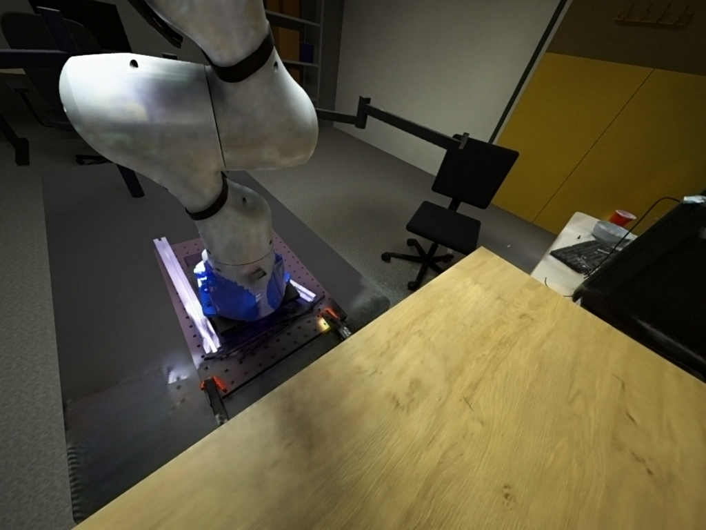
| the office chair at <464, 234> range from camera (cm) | 160.0 |
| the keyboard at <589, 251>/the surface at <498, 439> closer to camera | surface at <498, 439> |
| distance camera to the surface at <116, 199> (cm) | 74.2 |
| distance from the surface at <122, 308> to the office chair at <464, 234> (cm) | 169.5 |
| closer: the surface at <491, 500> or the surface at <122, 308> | surface at <491, 500> |
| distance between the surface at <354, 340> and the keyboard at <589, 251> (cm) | 140.1 |
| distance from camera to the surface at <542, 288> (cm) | 64.0 |
